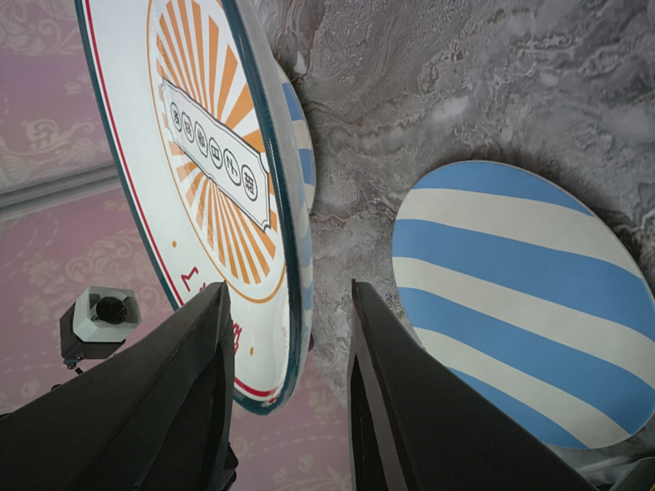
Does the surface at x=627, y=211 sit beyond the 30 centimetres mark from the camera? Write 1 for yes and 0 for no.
0
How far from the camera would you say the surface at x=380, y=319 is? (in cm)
Close to 8.4 centimetres.
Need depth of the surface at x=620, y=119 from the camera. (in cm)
I'd say 22.1 centimetres.
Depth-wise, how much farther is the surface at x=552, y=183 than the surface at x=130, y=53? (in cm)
That's about 3.3 centimetres.
